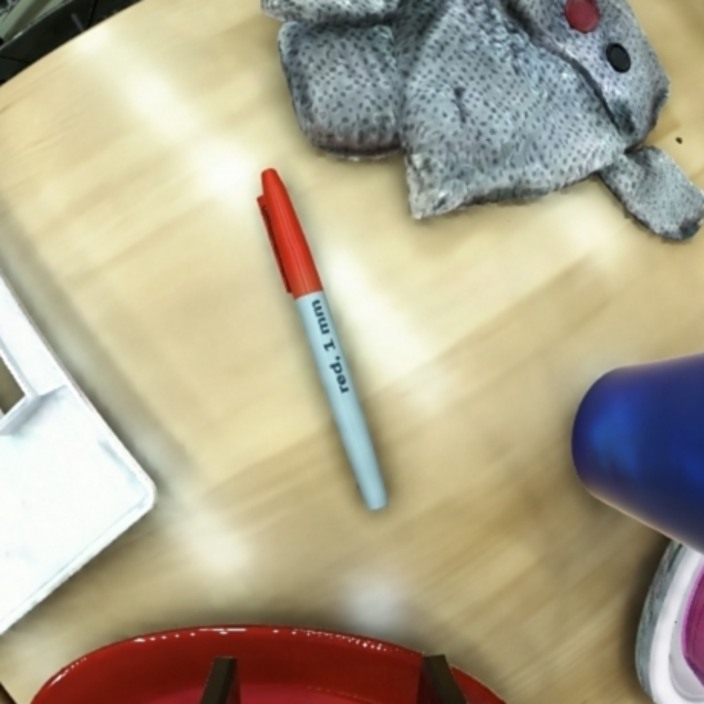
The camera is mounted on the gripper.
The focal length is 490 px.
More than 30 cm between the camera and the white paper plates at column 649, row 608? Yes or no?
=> No
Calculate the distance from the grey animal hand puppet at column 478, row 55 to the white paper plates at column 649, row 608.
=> 26.7 cm
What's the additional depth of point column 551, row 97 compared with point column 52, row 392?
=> 2.8 cm
